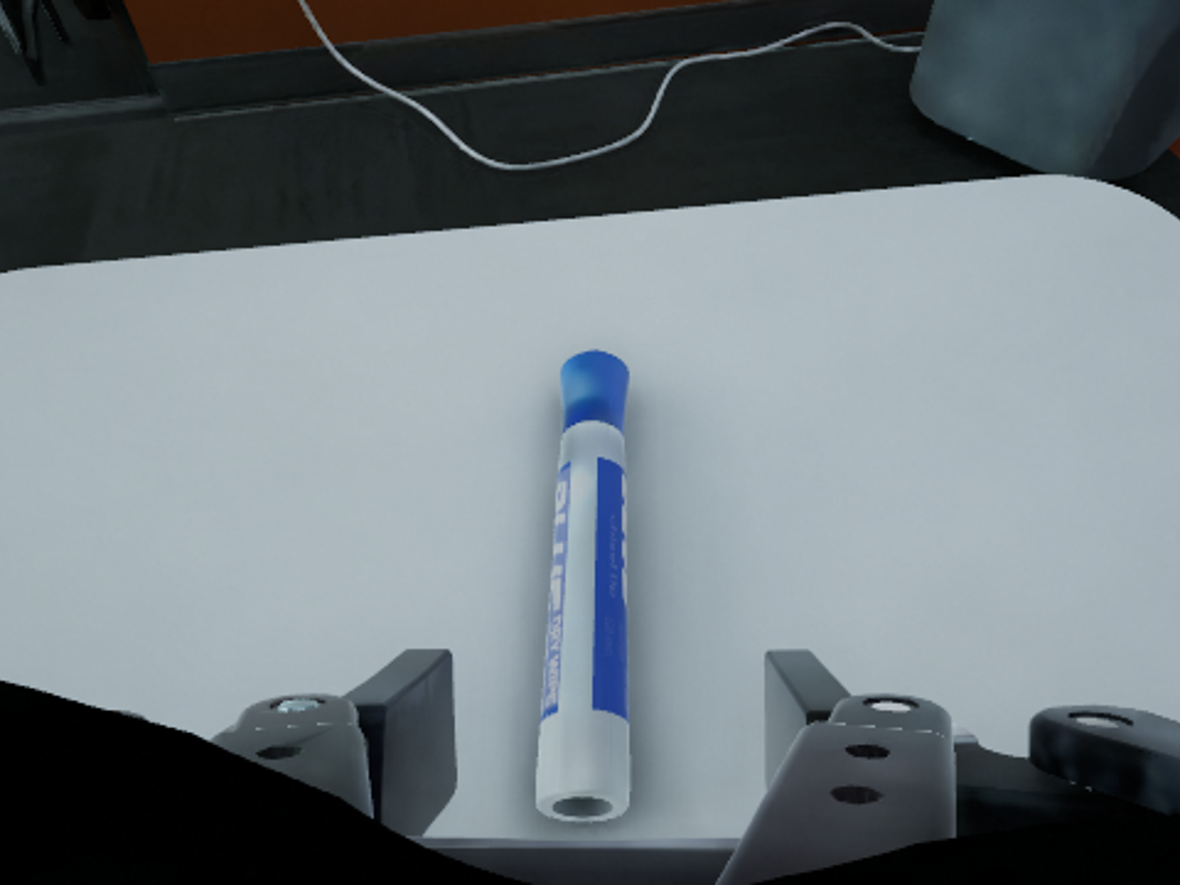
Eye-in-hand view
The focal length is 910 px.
The depth of the blue marker at (583, 495) is 212mm.
The width of the blue marker at (583, 495) is 17mm.
The longest measurement of the blue marker at (583, 495) is around 91mm.
